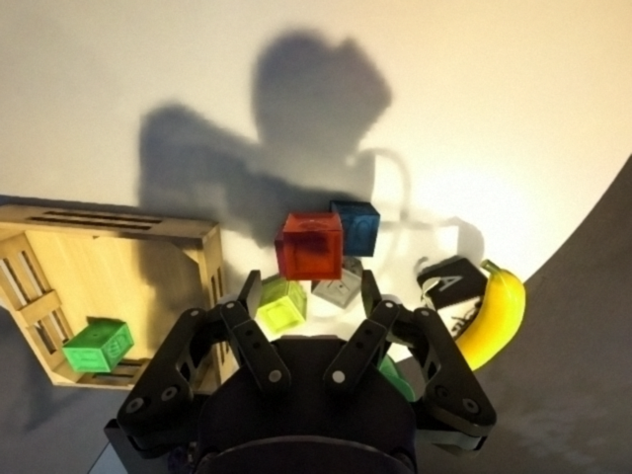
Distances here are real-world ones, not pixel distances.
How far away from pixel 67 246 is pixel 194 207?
0.656 feet

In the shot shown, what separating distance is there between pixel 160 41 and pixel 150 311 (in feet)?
1.216

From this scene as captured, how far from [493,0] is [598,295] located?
1.850 m

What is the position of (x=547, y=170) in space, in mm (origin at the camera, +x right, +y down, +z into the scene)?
(288, -83, 280)

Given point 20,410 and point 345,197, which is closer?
point 345,197

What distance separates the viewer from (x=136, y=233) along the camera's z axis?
0.261 meters

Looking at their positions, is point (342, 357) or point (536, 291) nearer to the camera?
point (342, 357)

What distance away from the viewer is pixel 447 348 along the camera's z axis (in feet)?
0.351

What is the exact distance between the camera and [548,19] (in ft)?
0.726

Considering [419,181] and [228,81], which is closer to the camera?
[228,81]

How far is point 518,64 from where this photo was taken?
236 millimetres

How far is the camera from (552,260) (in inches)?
46.29

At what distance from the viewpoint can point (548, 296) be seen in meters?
1.273

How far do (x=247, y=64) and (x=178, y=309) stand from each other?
0.363m

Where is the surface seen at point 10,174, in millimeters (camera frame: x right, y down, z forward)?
(-389, -80, 287)

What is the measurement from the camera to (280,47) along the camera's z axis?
23.2cm

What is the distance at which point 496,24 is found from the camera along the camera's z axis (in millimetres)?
223
